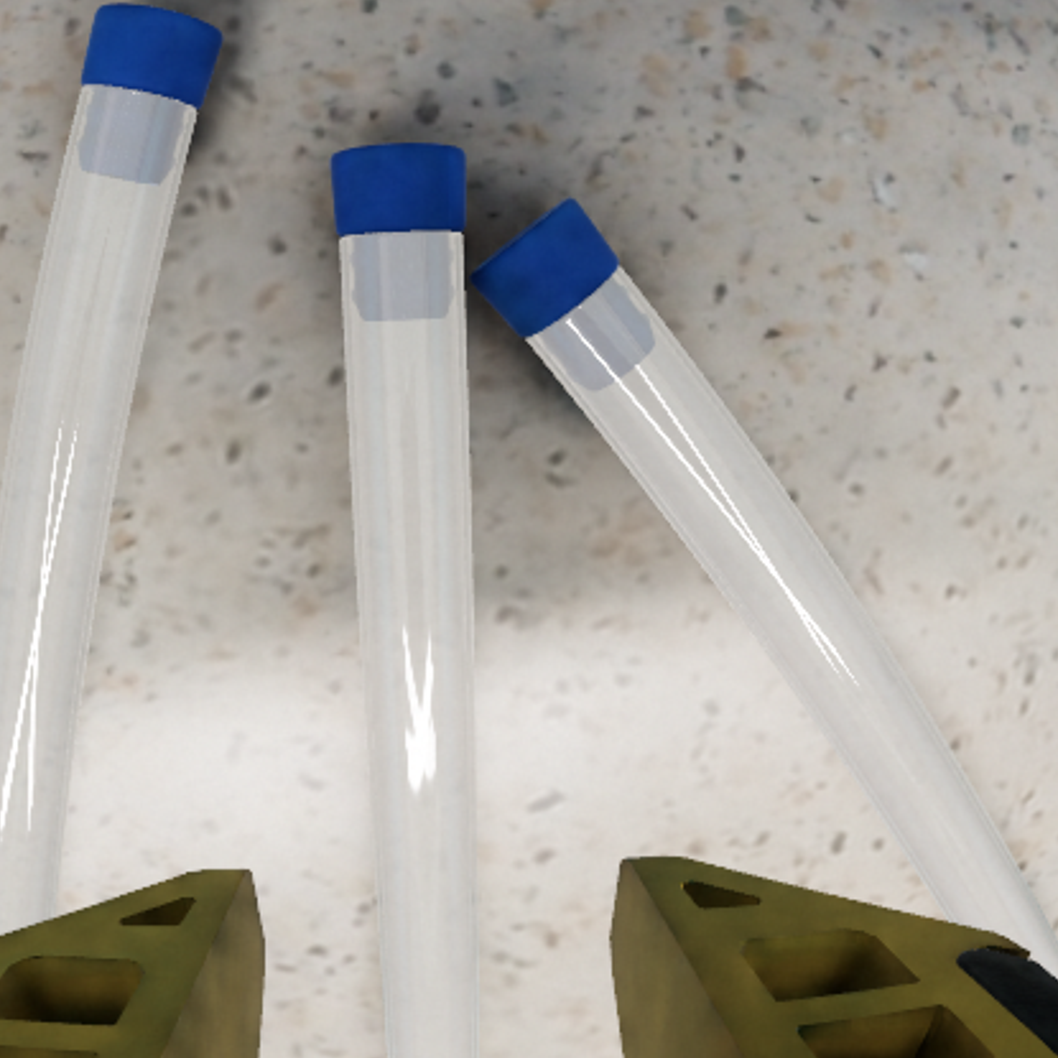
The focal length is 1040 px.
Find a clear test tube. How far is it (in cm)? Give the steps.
Pixel: (416, 916)
Edges: (364, 716), (473, 712)
Size in the image = √((473 − 364)² + (716 − 712)²) = 109 px
Actual size ≈ 1.4 cm
Distance from the camera = focal length × actual size ÷ size in the image = 1040 × 1.4 ÷ 109 = 13.4 cm
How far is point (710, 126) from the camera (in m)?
0.122
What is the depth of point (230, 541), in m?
0.137
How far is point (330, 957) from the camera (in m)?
0.155
